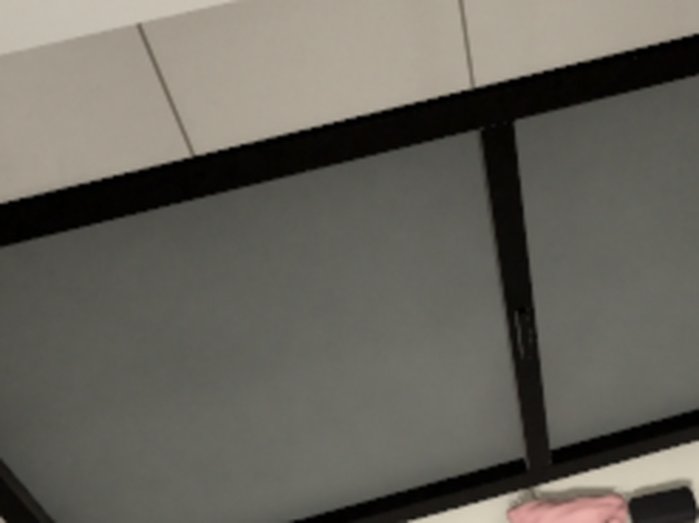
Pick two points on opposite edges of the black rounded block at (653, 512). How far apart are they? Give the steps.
Physical size ≈ 10.8 cm
Edge pixels: (629, 517), (695, 504)
Size in pixels = √((695 - 629)² + (517 - 504)²) = 67 px
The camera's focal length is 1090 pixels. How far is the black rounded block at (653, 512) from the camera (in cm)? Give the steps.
Depth = focal length × physical size / size in pixels = 1090 × 10.8 / 67 = 175.7 cm
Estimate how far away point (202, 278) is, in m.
1.336
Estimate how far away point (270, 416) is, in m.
1.574
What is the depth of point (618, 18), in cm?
118.1
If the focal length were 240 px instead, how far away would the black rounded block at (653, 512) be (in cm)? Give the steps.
Depth = focal length × physical size / size in pixels = 240 × 10.8 / 67 = 38.7 cm
